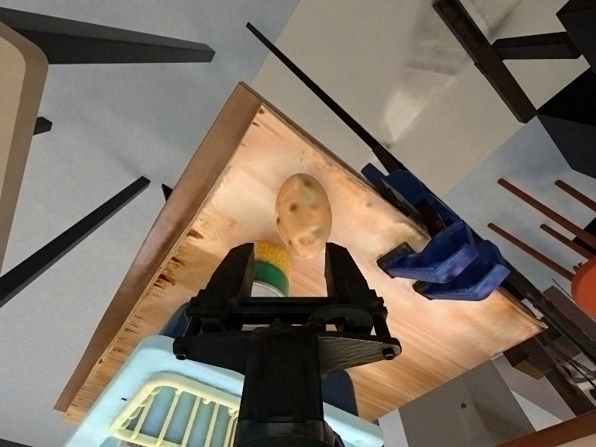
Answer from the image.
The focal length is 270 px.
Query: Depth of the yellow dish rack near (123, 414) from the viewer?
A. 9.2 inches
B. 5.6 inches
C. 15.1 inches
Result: A
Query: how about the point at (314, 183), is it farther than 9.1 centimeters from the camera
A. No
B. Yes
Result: B
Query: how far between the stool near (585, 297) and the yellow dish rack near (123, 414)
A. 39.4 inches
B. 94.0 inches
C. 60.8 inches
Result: A
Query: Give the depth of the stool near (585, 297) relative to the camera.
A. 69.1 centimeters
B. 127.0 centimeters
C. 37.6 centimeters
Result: A
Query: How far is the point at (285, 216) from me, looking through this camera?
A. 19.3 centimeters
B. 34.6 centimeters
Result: A
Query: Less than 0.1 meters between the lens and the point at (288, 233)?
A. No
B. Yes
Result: A
